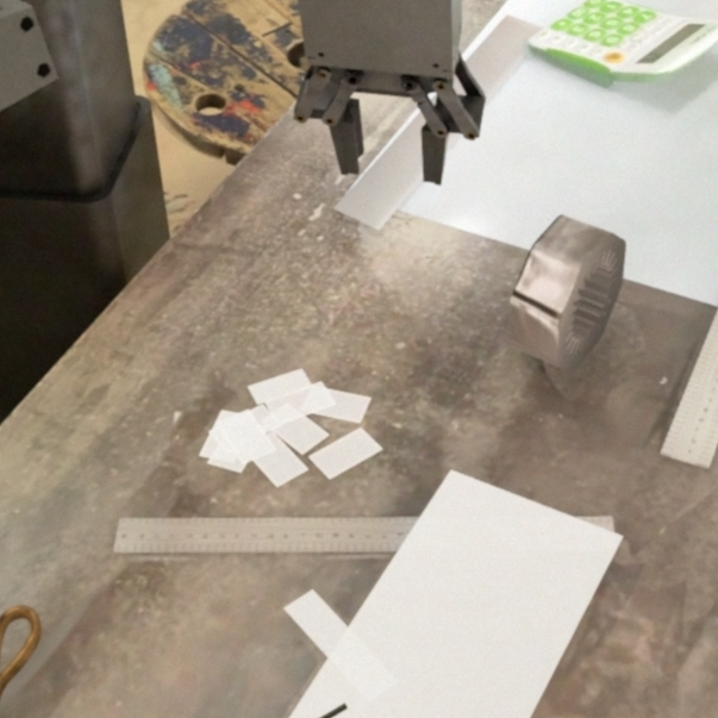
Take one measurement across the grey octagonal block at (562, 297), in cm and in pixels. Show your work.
Actual size: about 9.5 cm
Opposite edges: (539, 358), (592, 225)
Size in the image = sqrt((592 - 539)^2 + (358 - 225)^2) = 143 px
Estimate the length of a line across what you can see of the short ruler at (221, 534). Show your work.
Actual size: about 18.0 cm
Opposite edges: (116, 535), (409, 534)
Size in the image = sqrt((409 - 116)^2 + (535 - 534)^2) = 293 px
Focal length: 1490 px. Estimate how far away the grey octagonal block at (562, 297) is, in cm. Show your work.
Distance = focal length * actual size / size in the image = 1490 * 9.5 / 143 = 99.0 cm
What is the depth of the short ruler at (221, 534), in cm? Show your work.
Distance = focal length * actual size / size in the image = 1490 * 18.0 / 293 = 91.5 cm
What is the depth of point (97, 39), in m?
1.053
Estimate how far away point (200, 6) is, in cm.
186.0
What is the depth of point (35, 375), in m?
1.190
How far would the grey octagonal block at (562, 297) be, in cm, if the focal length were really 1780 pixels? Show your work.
Distance = focal length * actual size / size in the image = 1780 * 9.5 / 143 = 118.3 cm
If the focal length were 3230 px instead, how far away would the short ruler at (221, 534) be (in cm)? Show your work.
Distance = focal length * actual size / size in the image = 3230 * 18.0 / 293 = 198.4 cm
